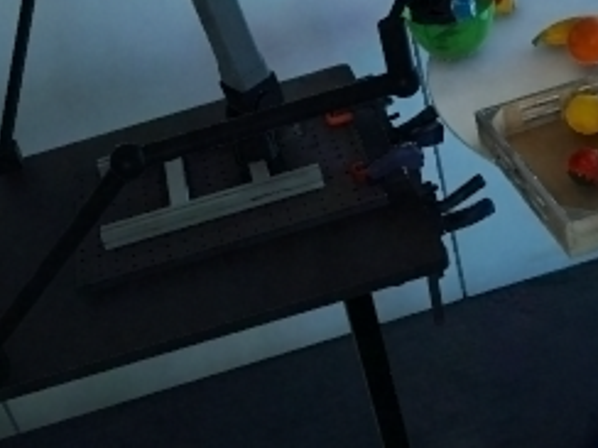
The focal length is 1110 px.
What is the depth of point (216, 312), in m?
1.444
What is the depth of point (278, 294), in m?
1.443
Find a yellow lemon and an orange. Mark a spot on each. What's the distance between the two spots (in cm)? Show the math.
Yellow lemon: at (582, 121), depth ≈ 152.1 cm
Orange: at (584, 45), depth ≈ 167.5 cm
Gap across the image ≈ 12.2 cm
Depth gap = 167.5 − 152.1 = 15.4 cm
Distance = √(gap across the image² + depth gap²) = √(12.2² + 15.4²) = 19.6 cm
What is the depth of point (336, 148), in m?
1.701
